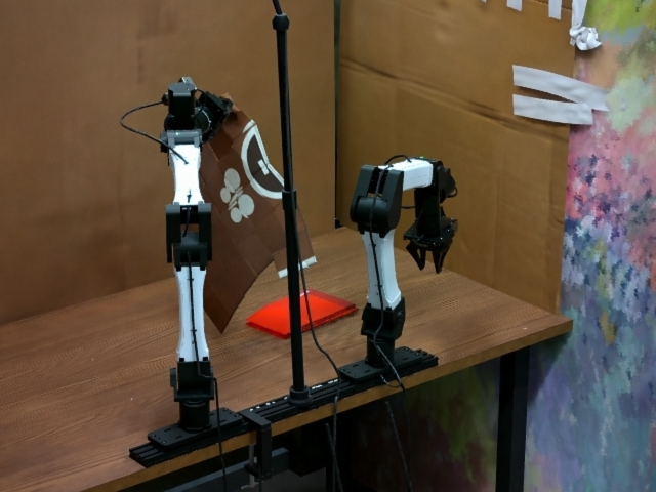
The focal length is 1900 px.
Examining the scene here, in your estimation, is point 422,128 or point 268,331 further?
point 422,128

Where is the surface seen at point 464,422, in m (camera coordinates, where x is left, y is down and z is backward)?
(-0.353, 0.457, -4.907)

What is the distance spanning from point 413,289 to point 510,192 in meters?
0.351

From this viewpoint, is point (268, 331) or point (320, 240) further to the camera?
point (320, 240)

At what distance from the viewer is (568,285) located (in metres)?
4.492

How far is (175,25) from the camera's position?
4.535 m

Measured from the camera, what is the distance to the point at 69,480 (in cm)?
374.8

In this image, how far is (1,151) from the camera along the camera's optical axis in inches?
170.28

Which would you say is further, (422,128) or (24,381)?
(422,128)

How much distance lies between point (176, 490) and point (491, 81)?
1465 mm

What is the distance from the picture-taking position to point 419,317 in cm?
451.4

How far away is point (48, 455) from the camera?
3.845 metres

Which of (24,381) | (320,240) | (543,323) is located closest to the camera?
(24,381)

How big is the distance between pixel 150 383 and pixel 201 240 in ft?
1.649

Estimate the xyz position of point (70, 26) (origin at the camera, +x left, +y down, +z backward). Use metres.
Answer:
(0.590, -0.503, -4.348)

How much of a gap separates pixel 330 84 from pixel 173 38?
52.4 cm

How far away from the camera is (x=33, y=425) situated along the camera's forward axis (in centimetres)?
397.0

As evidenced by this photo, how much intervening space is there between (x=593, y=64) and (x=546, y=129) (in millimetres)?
218

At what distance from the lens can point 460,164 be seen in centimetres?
466.8

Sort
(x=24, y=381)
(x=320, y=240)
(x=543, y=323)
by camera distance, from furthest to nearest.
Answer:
(x=320, y=240) → (x=543, y=323) → (x=24, y=381)

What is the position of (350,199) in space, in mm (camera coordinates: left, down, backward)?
(-58, -124, -5042)

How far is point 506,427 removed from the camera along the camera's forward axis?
4.620 m

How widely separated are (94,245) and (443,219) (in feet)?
2.807
